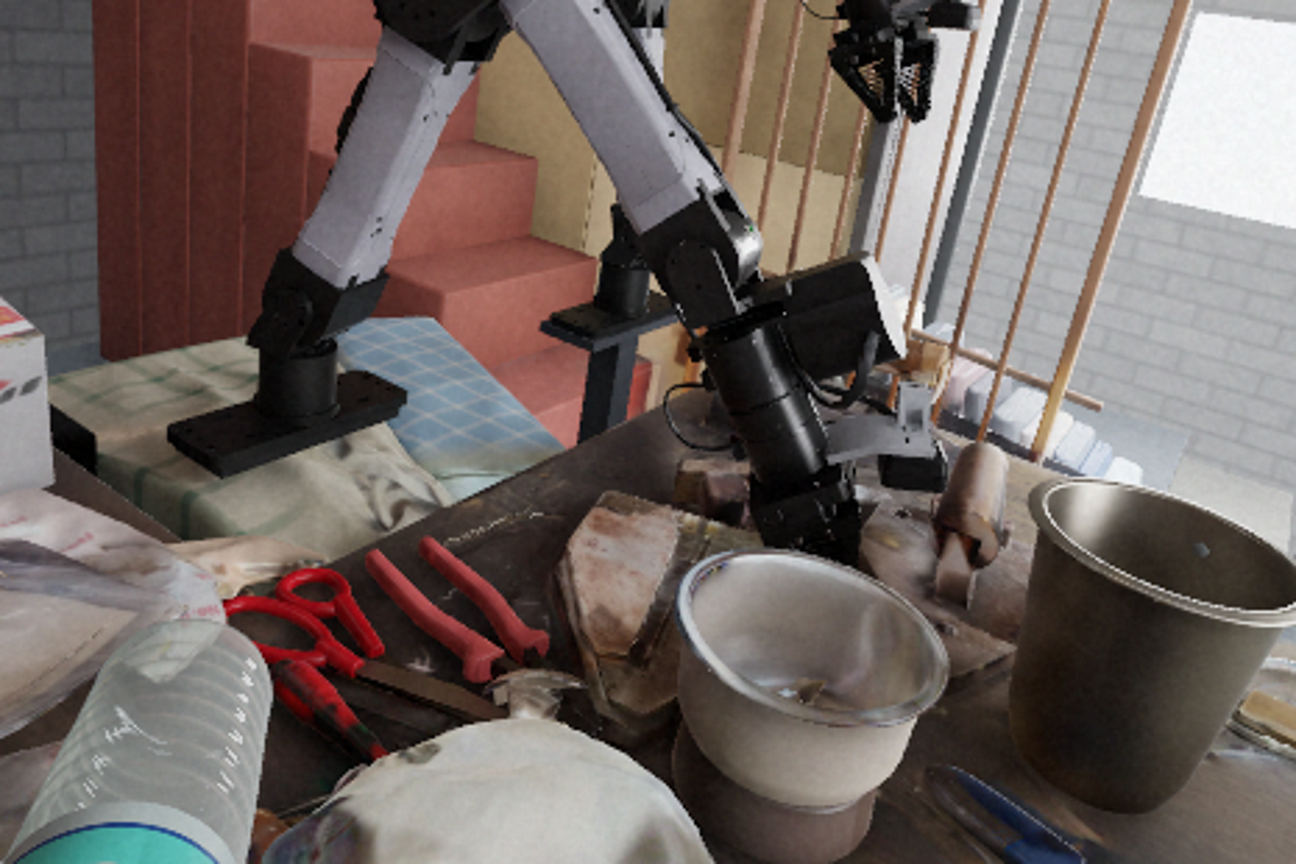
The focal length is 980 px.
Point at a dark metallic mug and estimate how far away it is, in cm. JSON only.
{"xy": [1121, 625], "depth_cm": 49.6}
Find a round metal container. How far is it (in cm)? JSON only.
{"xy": [804, 737], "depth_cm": 44.2}
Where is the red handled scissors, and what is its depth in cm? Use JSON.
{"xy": [441, 695], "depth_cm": 54.4}
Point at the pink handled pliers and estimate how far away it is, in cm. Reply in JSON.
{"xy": [475, 653], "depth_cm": 56.3}
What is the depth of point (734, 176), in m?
2.043
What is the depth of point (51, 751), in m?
0.431
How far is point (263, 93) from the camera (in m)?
2.108
